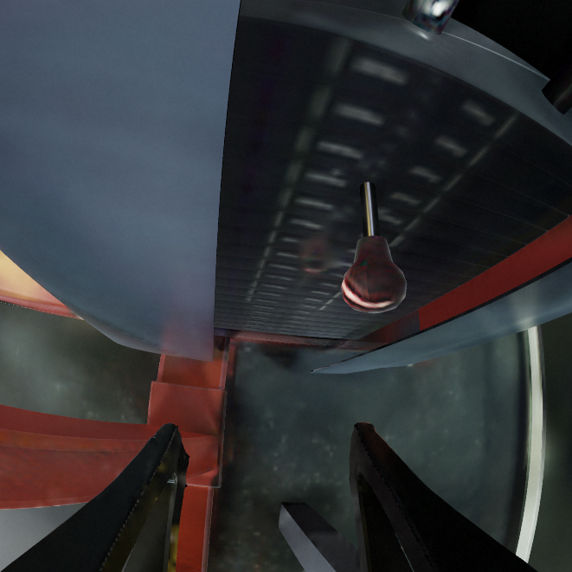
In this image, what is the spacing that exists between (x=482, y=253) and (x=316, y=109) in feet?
0.566

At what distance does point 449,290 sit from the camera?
0.925 feet

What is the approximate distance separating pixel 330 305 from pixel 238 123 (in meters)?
0.238

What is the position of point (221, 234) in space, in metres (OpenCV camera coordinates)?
(-0.041, -0.033, 0.203)

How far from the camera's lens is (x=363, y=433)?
81 mm

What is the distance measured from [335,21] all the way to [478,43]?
0.344ft

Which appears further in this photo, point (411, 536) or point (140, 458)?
point (140, 458)

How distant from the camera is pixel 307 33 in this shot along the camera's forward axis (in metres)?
0.080

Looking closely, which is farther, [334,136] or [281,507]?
[281,507]

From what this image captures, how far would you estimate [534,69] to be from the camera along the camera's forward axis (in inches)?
5.65

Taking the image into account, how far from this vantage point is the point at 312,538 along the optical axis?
0.989ft

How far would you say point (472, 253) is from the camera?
0.693ft

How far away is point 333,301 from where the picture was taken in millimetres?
320

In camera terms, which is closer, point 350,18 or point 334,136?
point 350,18

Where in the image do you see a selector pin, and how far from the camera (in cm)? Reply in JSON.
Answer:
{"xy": [369, 283], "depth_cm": 12.5}

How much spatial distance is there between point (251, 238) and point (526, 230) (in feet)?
0.618

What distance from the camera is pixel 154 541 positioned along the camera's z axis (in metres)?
0.063

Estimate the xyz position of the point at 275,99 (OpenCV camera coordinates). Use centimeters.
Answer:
(-0.3, -6.9, 10.7)
